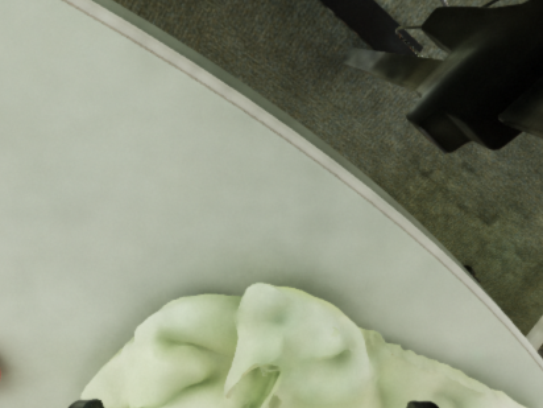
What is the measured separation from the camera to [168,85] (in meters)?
0.098

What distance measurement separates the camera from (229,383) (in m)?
0.108

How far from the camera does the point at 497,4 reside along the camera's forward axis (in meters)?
0.716

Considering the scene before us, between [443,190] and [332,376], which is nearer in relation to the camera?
[332,376]

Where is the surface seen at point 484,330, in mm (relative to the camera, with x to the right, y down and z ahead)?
(92, 55, 143)

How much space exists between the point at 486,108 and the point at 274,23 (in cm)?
71.2

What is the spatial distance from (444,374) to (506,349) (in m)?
0.030

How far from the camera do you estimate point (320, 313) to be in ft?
0.382

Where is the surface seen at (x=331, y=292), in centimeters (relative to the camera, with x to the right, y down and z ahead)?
(2.4, 3.6, 13.3)

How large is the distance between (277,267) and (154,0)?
77.7 centimetres

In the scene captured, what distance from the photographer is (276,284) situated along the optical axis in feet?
0.431

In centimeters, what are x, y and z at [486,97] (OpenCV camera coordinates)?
(7.4, -3.6, 11.6)

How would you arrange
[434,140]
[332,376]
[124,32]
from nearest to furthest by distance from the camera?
[124,32], [332,376], [434,140]

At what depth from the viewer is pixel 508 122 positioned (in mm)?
114

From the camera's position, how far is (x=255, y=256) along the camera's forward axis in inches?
4.94

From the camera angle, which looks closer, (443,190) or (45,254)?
(45,254)

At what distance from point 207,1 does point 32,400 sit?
75.8cm

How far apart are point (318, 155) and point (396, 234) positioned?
1.67 inches

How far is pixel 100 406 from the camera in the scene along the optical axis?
0.089 metres

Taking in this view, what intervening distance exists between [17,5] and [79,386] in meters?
0.159

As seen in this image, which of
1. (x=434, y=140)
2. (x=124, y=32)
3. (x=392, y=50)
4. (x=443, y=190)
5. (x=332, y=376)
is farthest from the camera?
(x=443, y=190)

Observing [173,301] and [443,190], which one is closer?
[173,301]

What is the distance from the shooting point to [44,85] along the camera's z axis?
98 mm
